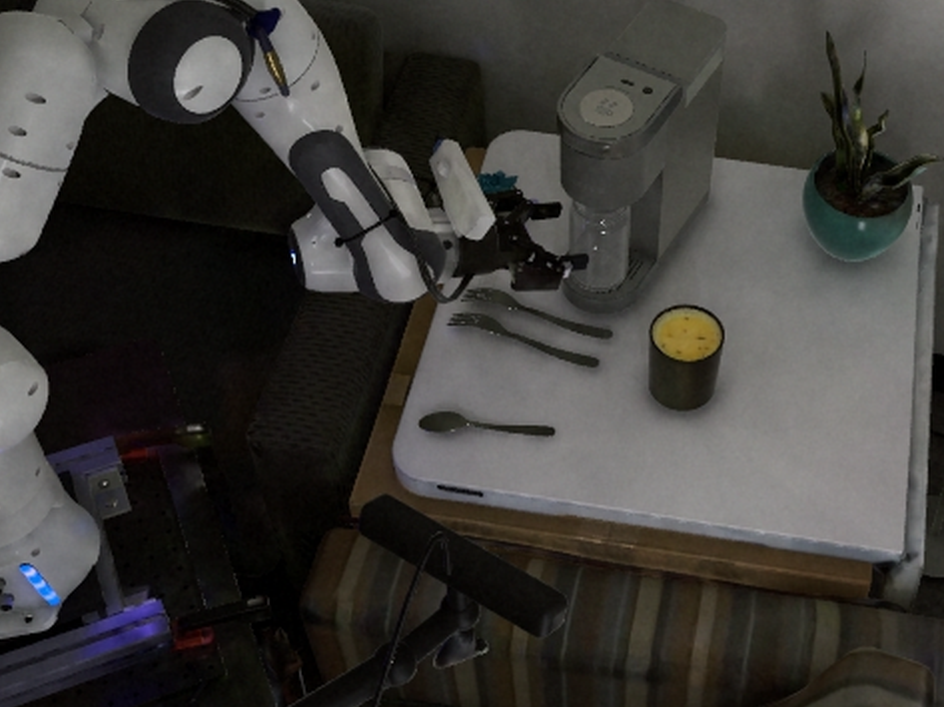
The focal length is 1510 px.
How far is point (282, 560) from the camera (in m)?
2.085
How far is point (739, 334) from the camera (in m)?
1.911
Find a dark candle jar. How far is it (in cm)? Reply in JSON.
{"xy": [695, 354], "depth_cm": 176.5}
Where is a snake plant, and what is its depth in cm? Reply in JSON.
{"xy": [861, 212], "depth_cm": 192.5}
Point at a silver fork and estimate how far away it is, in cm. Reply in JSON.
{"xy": [577, 360], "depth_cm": 186.9}
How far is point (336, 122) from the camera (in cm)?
144.9
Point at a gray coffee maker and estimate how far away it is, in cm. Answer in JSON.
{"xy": [621, 134], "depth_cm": 168.7}
